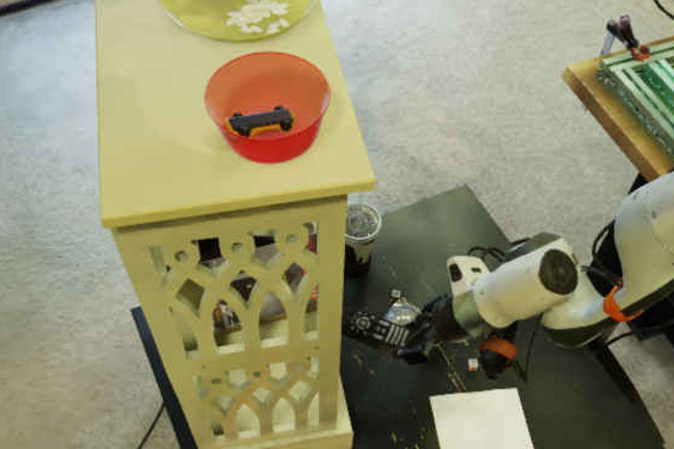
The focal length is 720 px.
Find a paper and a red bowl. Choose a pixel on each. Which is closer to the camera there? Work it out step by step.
Paper: at (487, 416), depth ≈ 133.4 cm
Red bowl: at (223, 97), depth ≈ 71.5 cm
Comparison: 71.5 < 133.4
Answer: red bowl
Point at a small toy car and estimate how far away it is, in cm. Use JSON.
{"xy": [237, 121], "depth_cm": 69.7}
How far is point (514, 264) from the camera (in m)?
1.05
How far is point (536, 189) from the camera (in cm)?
214.4
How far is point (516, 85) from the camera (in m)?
2.39
